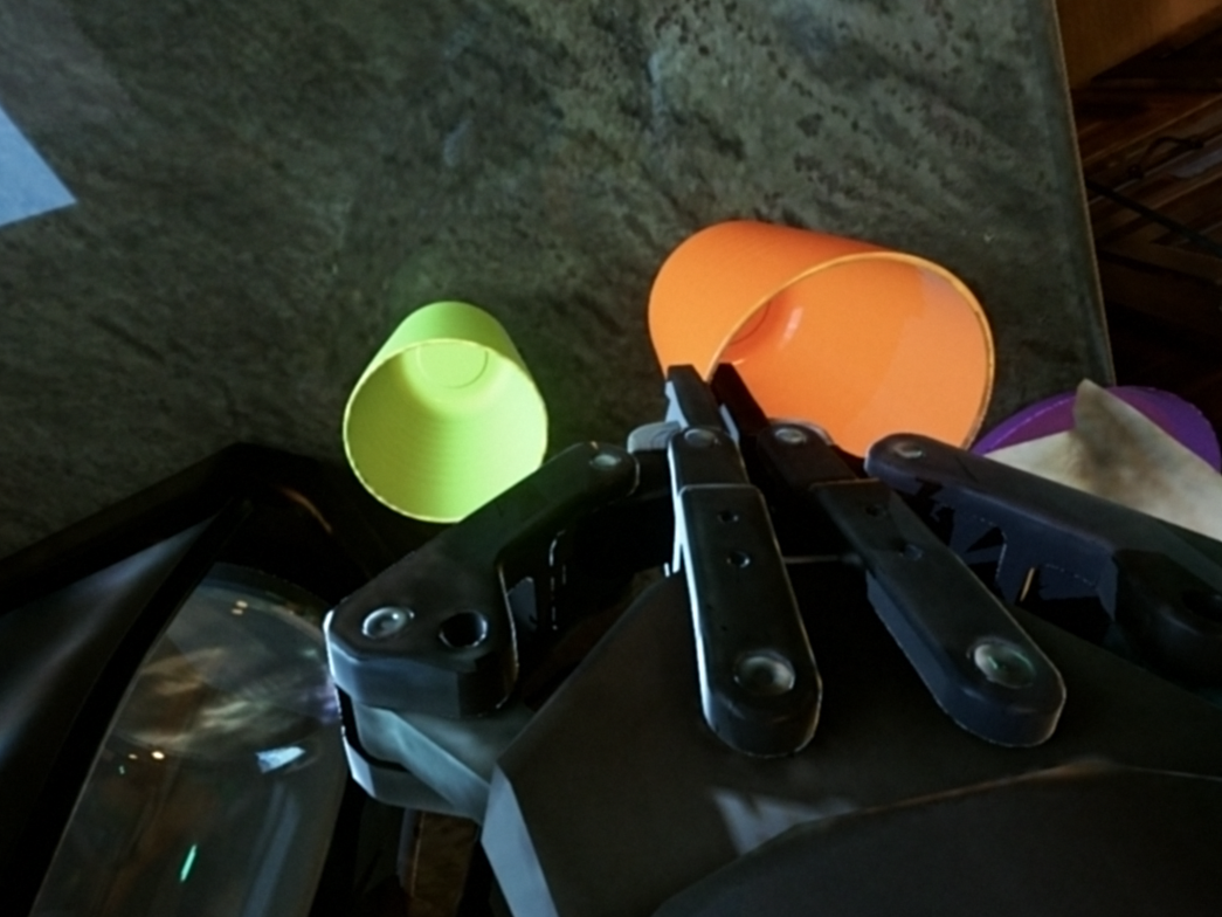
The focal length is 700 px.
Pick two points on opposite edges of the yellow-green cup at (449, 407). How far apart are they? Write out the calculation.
Actual size ≈ 7.7 cm
Opposite edges: (355, 471), (522, 359)
Apparent size = √((522 - 355)² + (471 - 359)²) = 201 px
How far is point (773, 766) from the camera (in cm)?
7.1
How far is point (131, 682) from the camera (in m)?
0.222
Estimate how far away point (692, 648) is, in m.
0.086
